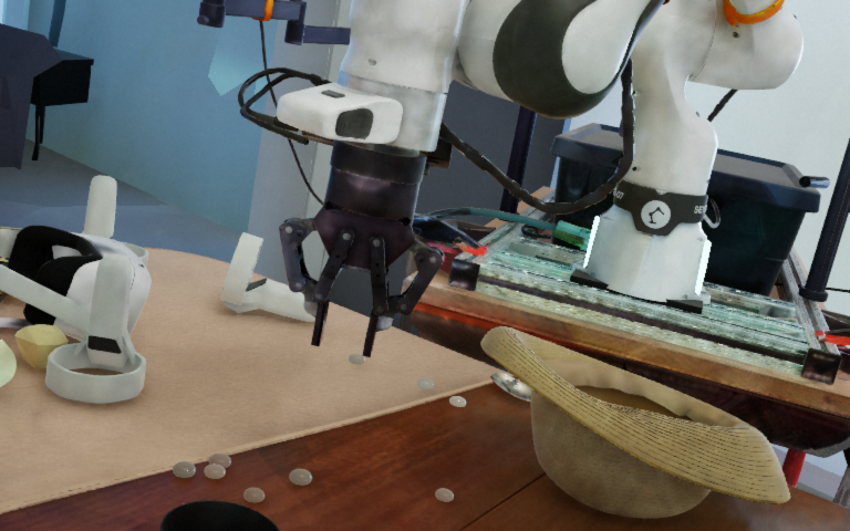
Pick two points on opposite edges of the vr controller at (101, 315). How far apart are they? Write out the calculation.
True size ≈ 14.1 cm
Endpoints: (92, 402), (108, 254)
Size in the image = sqrt((108 - 92)^2 + (402 - 254)^2) = 149 px
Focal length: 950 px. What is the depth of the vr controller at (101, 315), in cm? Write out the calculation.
Distance = focal length * true size / size in the image = 950 * 14.1 / 149 = 89.9 cm
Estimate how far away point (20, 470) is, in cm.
75.7
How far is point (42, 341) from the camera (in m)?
0.93
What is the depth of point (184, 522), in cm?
68.0
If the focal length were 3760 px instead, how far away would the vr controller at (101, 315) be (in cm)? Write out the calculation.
Distance = focal length * true size / size in the image = 3760 * 14.1 / 149 = 355.8 cm
